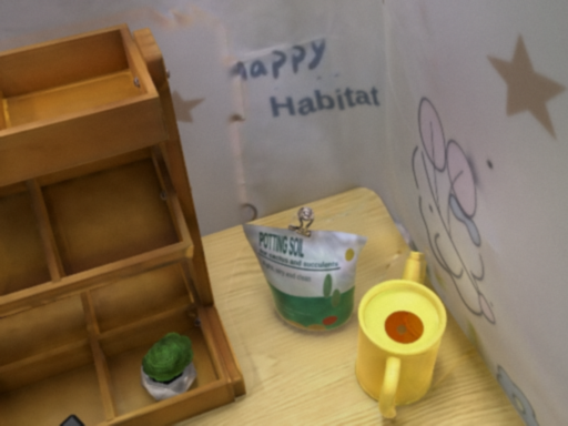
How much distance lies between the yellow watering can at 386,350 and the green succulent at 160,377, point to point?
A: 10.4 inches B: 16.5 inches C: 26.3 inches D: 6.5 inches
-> A: 10.4 inches
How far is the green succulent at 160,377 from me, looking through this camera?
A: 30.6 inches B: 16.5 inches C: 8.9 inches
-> A: 30.6 inches
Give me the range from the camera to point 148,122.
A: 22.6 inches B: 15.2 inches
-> A: 22.6 inches
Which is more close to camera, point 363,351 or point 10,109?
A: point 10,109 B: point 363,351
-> A: point 10,109
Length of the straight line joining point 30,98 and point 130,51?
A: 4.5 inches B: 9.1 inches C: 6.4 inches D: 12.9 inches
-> A: 4.5 inches
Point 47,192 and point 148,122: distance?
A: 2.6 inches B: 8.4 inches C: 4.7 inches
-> B: 8.4 inches
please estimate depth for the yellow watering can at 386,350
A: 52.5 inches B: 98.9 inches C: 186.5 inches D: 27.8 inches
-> D: 27.8 inches
